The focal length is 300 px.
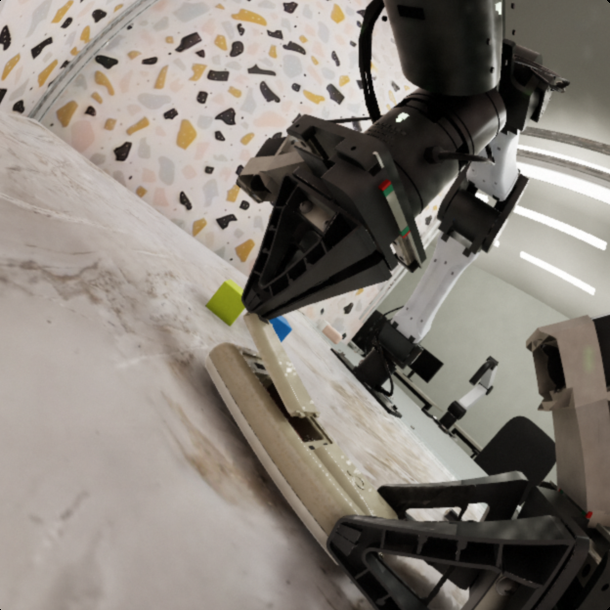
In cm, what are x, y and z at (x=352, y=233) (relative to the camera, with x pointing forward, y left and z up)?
(12.4, -2.0, 3.1)

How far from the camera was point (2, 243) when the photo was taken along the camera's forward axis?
3.34 inches

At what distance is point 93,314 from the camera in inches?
4.56

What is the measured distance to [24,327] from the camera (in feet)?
0.237

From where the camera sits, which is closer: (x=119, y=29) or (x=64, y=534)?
(x=64, y=534)

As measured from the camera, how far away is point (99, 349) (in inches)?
4.00

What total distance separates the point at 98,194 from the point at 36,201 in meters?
0.152

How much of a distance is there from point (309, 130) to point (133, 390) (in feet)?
0.462

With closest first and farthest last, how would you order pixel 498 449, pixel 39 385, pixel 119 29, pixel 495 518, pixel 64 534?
pixel 64 534 < pixel 39 385 < pixel 495 518 < pixel 119 29 < pixel 498 449

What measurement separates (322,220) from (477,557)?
0.157m

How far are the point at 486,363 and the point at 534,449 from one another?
3.488 ft

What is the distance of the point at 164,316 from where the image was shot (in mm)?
177

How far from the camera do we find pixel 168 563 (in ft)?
0.163

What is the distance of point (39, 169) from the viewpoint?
0.574 feet

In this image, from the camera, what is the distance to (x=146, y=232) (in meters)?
0.304

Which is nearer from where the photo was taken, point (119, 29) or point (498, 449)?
point (119, 29)

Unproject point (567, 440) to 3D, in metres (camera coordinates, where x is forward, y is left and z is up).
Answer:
(0.074, -0.103, -0.053)
